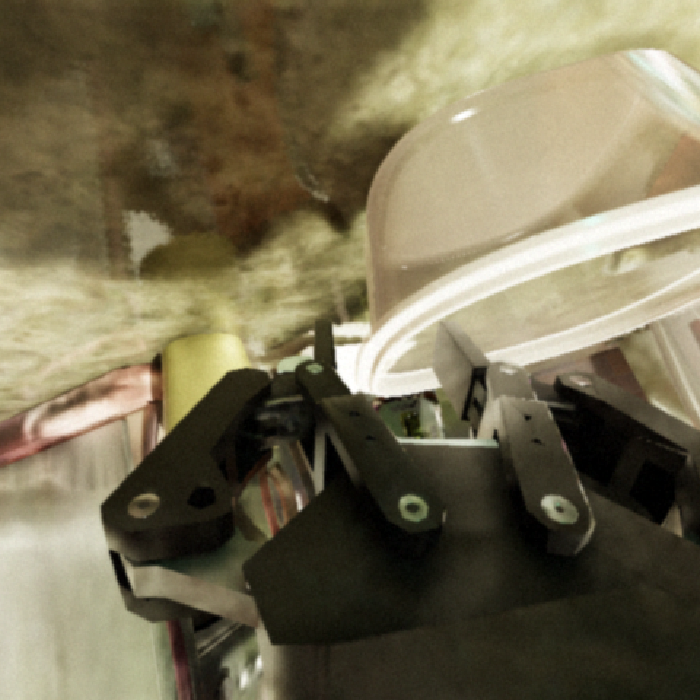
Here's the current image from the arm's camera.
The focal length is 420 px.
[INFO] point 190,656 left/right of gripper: Left.
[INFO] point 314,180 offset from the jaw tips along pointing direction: 4.4 cm.
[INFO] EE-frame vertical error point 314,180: 5.8 cm up.
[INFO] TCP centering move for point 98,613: 18.2 cm to the left and 23.8 cm down.
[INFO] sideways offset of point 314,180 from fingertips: 2.6 cm to the left.
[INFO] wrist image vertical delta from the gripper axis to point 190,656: 23.6 cm down.
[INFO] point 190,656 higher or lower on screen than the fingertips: Lower.
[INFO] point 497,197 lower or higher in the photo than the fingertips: Higher.
